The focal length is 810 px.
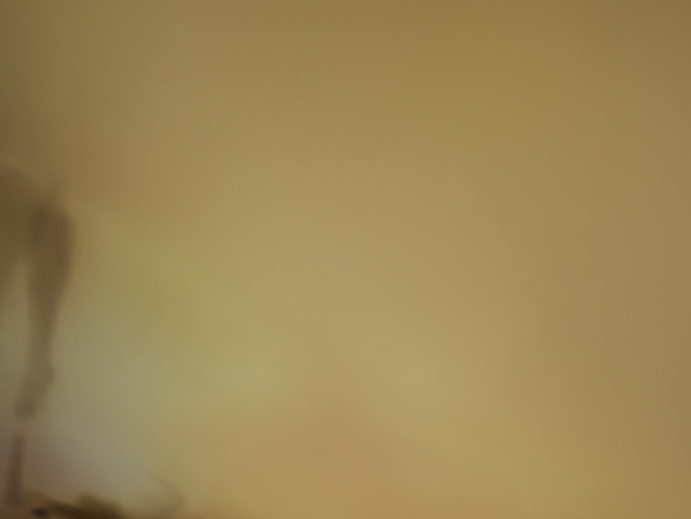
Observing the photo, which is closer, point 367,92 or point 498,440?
point 367,92

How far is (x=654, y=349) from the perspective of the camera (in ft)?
1.179

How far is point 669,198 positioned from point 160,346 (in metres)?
0.282

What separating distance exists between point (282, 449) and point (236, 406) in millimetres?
37

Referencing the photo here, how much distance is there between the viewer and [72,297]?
465mm

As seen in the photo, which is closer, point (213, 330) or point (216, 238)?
point (216, 238)

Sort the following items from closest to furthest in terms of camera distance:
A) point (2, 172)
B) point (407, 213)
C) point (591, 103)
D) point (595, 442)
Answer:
point (591, 103)
point (407, 213)
point (595, 442)
point (2, 172)

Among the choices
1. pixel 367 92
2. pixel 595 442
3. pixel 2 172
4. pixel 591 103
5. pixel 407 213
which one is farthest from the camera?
pixel 2 172

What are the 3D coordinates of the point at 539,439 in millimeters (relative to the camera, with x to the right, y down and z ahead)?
(97, 90, 406)

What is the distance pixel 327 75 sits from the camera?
0.344 meters

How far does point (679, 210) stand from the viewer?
1.062 ft

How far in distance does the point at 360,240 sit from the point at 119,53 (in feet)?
0.459

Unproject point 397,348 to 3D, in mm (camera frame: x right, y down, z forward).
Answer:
(26, 45, 406)

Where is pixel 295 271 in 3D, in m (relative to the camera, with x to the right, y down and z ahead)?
(-0.025, 0.006, 0.403)

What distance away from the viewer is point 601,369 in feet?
1.225

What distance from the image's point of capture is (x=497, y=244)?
0.359 m

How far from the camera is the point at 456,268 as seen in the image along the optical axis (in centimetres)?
37.2

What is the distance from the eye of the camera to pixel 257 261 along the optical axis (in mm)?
407

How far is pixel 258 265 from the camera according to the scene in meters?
0.409

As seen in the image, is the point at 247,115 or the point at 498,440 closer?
the point at 247,115

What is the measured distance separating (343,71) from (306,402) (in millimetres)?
191

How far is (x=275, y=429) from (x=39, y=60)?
0.233 m

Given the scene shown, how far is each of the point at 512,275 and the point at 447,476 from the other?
0.444 feet
